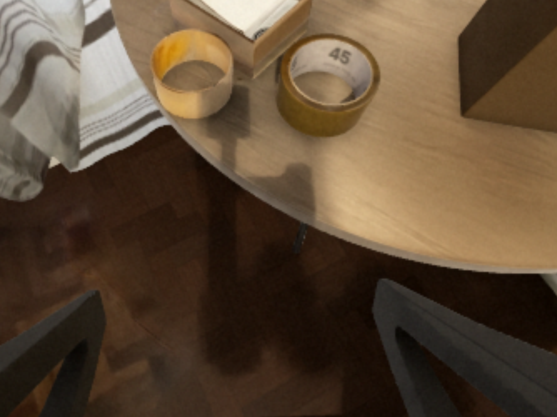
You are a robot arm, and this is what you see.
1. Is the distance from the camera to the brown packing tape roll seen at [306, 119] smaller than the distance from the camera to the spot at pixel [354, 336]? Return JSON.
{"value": true}
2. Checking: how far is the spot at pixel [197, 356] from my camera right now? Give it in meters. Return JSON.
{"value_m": 0.962}
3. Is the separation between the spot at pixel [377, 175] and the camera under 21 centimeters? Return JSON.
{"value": false}
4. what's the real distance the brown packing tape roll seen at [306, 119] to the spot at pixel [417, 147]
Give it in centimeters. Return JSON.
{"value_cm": 11.9}
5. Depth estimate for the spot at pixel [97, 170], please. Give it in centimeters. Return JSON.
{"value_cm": 109.1}
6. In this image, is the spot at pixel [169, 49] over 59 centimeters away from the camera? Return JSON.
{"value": false}
